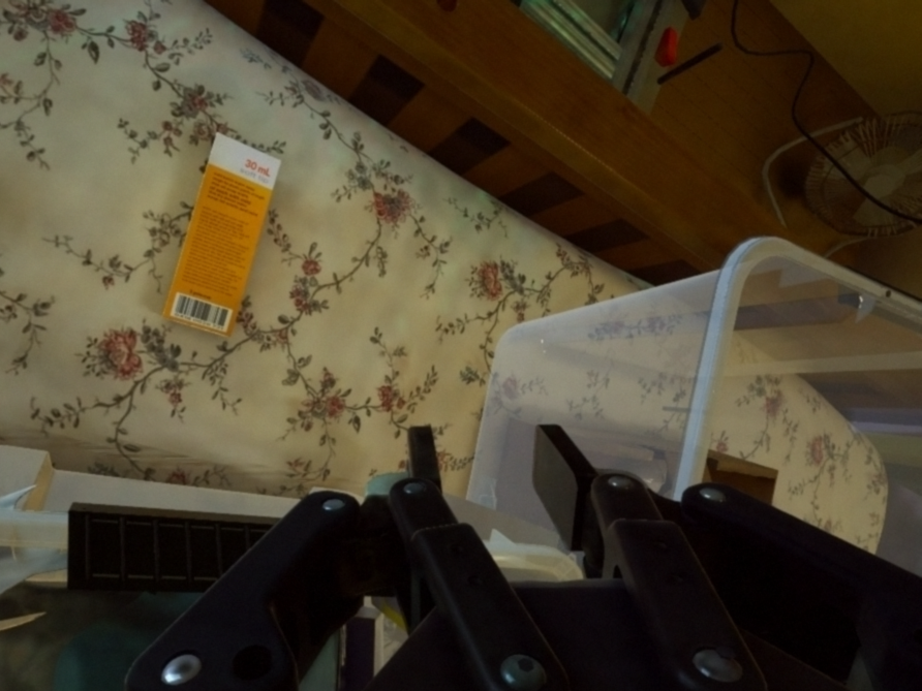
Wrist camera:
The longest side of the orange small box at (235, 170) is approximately 13.8 cm.
